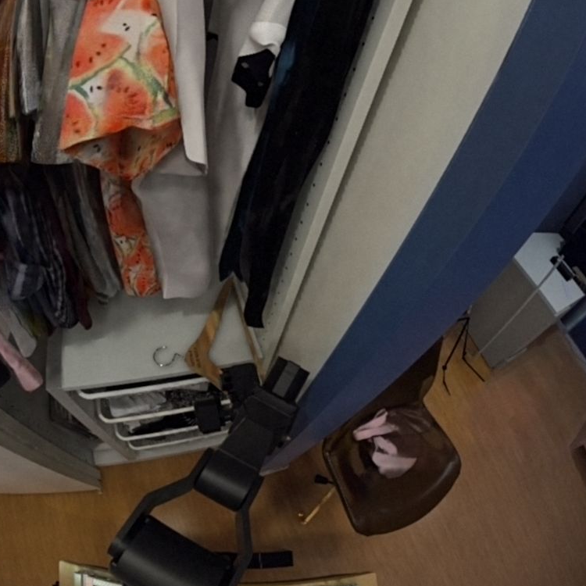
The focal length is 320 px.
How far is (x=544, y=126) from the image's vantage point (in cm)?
16.3

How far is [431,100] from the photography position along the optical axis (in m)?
0.247

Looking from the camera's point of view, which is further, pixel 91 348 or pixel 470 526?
pixel 470 526

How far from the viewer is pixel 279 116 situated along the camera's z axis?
352 millimetres

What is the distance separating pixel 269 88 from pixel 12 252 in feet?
1.376

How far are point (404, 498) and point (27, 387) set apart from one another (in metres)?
1.109

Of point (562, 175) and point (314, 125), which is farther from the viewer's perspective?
point (314, 125)

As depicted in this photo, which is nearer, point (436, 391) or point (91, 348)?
point (91, 348)

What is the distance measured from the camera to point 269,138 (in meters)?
0.380

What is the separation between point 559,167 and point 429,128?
5.39 inches

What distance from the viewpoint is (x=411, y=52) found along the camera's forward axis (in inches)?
9.84

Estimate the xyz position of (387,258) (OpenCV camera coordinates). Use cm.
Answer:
(10.6, -3.9, 34.8)

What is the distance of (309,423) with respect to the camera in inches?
24.04

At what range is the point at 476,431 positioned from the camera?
165.0 cm

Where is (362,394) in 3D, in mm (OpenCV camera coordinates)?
(129, 188, 563)

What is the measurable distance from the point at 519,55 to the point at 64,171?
545 millimetres

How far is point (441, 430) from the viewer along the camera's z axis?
1.083 metres
